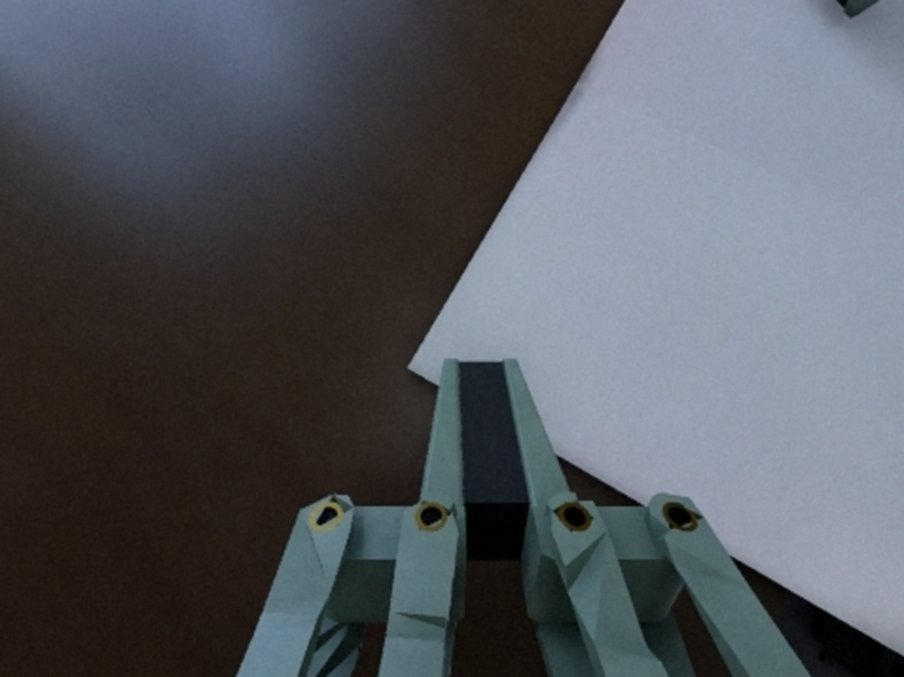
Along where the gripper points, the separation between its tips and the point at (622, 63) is 12.5 cm.
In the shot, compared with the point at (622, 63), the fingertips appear lower.
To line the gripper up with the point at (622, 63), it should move 7.1 cm to the right and 9.2 cm up.
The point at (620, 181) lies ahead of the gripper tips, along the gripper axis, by 8.3 cm.
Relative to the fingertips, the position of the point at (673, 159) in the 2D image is higher.
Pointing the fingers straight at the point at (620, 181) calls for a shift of 6.5 cm to the right and 4.8 cm up.
